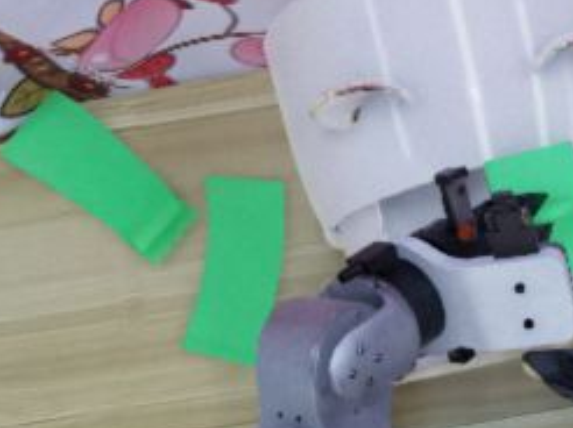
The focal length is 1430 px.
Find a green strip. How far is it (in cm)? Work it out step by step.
Location: (238, 236)
Endpoints: (224, 360), (249, 179)
Size in the image = sqrt((249 - 224)^2 + (360 - 179)^2) = 183 px
Actual size: about 14.0 cm
Distance from the camera = focal length * actual size / size in the image = 1430 * 14.0 / 183 = 109.4 cm
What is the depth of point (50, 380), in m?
1.101
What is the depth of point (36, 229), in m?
1.125
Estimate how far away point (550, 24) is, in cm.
86.7
